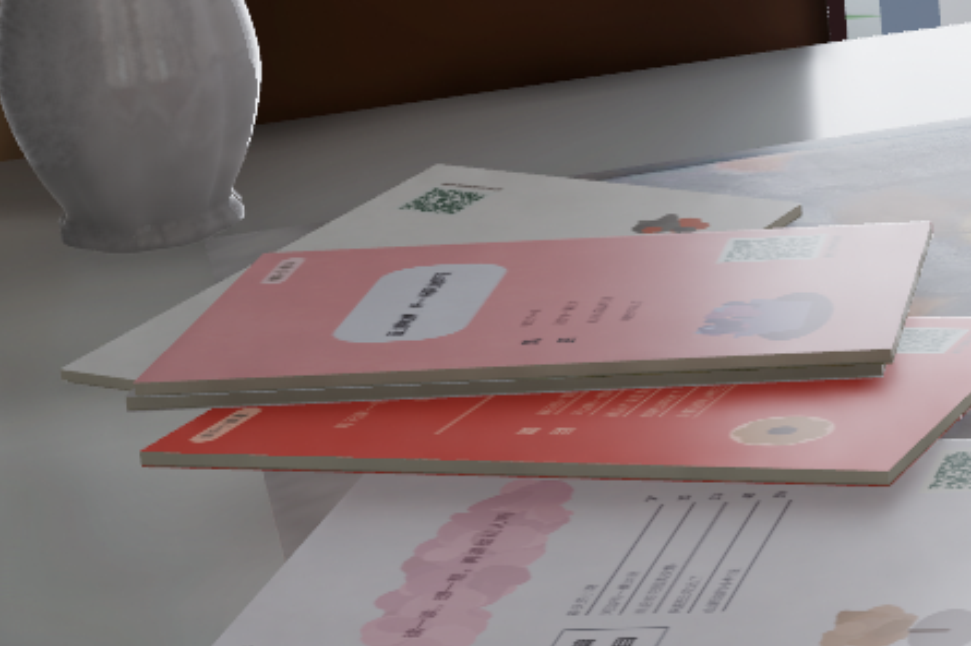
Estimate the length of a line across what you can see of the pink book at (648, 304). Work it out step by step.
Actual size: about 23.9 cm
Opposite edges: (189, 326), (914, 292)
Size in the image = sqrt((914 - 189)^2 + (326 - 292)^2) = 726 px
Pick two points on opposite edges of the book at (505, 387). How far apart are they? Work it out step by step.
Actual size: about 23.8 cm
Opposite edges: (126, 400), (883, 375)
Size in the image = sqrt((883 - 126)^2 + (400 - 375)^2) = 757 px
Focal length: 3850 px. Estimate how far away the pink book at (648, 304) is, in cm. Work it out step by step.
Distance from the camera = focal length * actual size / size in the image = 3850 * 23.9 / 726 = 126.7 cm
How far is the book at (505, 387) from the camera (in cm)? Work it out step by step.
Distance from the camera = focal length * actual size / size in the image = 3850 * 23.8 / 757 = 121.0 cm
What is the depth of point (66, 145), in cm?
139.3
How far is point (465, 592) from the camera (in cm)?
106.8
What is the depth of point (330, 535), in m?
1.120
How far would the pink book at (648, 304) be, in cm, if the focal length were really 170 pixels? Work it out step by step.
Distance from the camera = focal length * actual size / size in the image = 170 * 23.9 / 726 = 5.6 cm
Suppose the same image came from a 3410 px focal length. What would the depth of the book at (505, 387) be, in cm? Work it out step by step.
Distance from the camera = focal length * actual size / size in the image = 3410 * 23.8 / 757 = 107.2 cm
